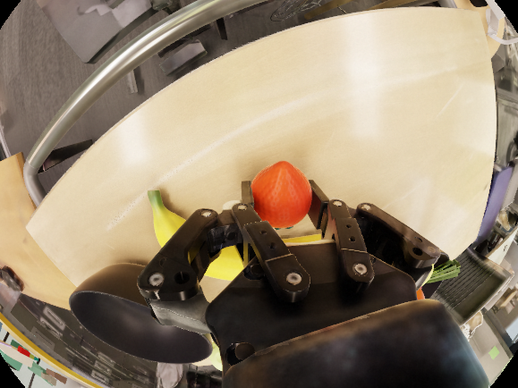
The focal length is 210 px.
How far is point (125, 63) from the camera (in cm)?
13.1
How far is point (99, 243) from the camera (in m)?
0.181
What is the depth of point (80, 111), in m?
0.144
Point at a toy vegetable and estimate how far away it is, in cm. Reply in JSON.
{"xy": [452, 272], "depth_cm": 15.3}
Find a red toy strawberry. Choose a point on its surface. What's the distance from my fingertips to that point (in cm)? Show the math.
Where the fingertips would meet: pixel (276, 191), depth ≈ 16.4 cm
Red toy strawberry: pixel (284, 208), depth ≈ 12.7 cm
Forward = object depth - fingertip depth = 12.7 - 16.4 = -3.7 cm
Right of the fingertips ≈ 0.2 cm
Down from the fingertips ≈ 1.0 cm
Straight-line distance = √(forward² + right² + down²) = √((-3.7)² + 0.2² + 1.0²) = 3.8 cm
